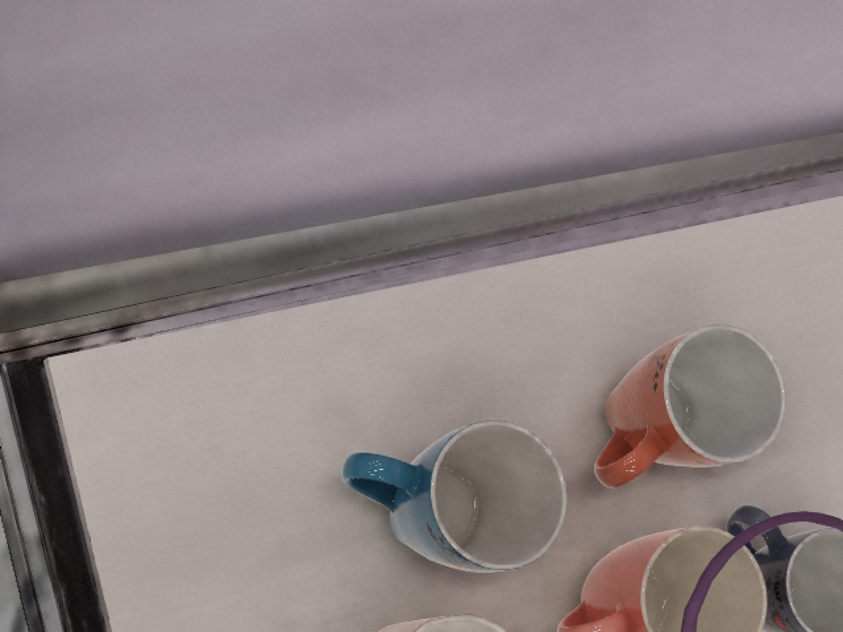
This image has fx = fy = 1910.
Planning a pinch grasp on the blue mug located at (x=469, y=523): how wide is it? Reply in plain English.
For the blue mug located at (x=469, y=523), the width is 7.8 centimetres.
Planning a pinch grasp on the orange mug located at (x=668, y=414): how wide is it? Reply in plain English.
For the orange mug located at (x=668, y=414), the width is 7.6 centimetres.
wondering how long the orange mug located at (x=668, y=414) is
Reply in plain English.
Along its longest axis, the orange mug located at (x=668, y=414) measures 11.5 centimetres.
